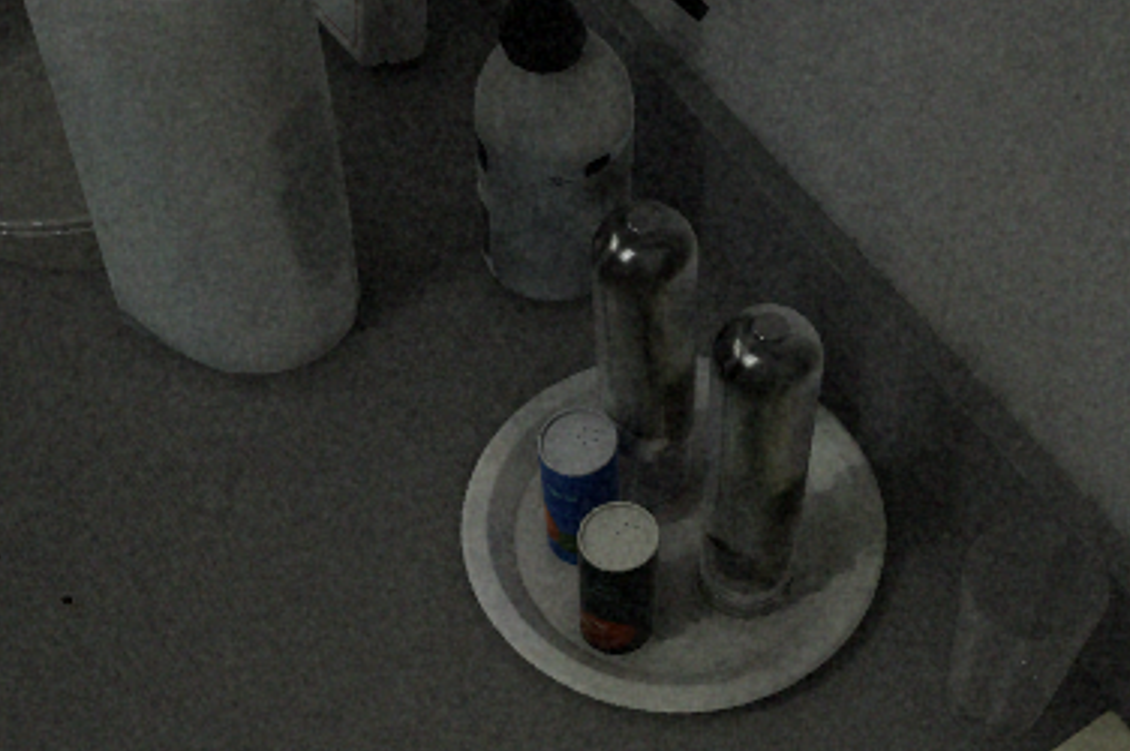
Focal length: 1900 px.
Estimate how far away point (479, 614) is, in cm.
102.7
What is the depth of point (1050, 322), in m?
0.916
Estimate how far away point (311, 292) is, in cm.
105.7
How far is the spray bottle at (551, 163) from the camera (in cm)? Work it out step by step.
Real span ≈ 8.4 cm
Opposite edges: (478, 163), (630, 163)
Apparent span = 630 − 478 = 152 px
Distance = focal length × real span ÷ apparent span = 1900 × 8.4 ÷ 152 = 105.0 cm
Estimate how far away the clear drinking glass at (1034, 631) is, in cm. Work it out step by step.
Real span ≈ 6.4 cm
Opposite edges: (955, 620), (1085, 639)
Apparent span = √((1085 − 955)² + (639 − 620)²) = 131 px
Distance = focal length × real span ÷ apparent span = 1900 × 6.4 ÷ 131 = 92.8 cm
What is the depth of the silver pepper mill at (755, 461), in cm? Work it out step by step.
Real span ≈ 4.9 cm
Opposite edges: (706, 459), (808, 465)
Apparent span = √((808 − 706)² + (465 − 459)²) = 102 px
Distance = focal length × real span ÷ apparent span = 1900 × 4.9 ÷ 102 = 91.3 cm
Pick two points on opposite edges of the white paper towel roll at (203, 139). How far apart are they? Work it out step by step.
Real span ≈ 13.7 cm
Opposite edges: (75, 162), (333, 116)
Apparent span = √((333 − 75)² + (162 − 116)²) = 262 px
